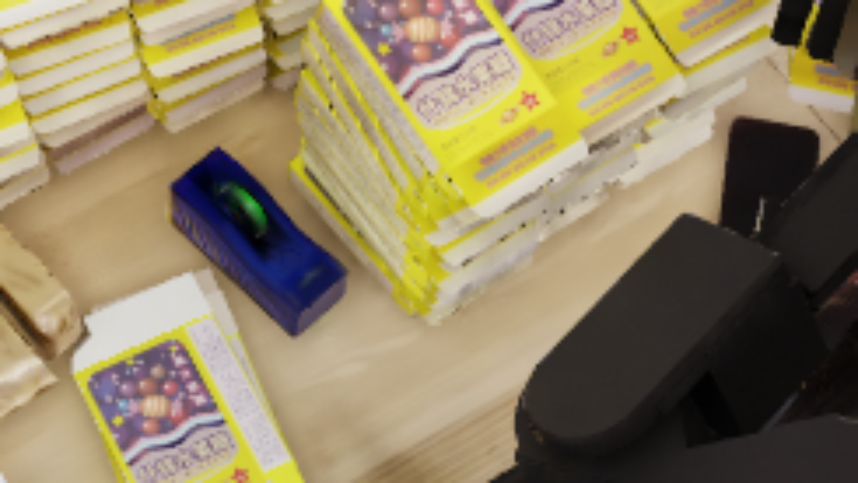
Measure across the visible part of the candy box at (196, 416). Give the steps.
Actual span ≈ 12.4 cm
Endpoints: (115, 459), (252, 388)
Span in the image = √((252 − 115)² + (459 − 388)²) = 154 px
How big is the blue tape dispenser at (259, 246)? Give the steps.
Actual span ≈ 16.5 cm
Endpoints: (184, 171), (325, 312)
Span in the image = √((325 − 184)² + (312 − 171)²) = 199 px
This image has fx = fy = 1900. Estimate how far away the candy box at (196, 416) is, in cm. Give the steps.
Distance = focal length × actual span / span in the image = 1900 × 12.4 / 154 = 153.0 cm
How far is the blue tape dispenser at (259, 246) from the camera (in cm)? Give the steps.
Distance = focal length × actual span / span in the image = 1900 × 16.5 / 199 = 157.5 cm
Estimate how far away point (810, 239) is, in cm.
110.9
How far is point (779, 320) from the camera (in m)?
1.09
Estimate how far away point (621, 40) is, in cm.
137.3
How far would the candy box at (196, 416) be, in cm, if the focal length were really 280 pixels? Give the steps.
Distance = focal length × actual span / span in the image = 280 × 12.4 / 154 = 22.5 cm
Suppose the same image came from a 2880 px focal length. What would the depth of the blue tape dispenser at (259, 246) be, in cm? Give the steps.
Distance = focal length × actual span / span in the image = 2880 × 16.5 / 199 = 238.8 cm
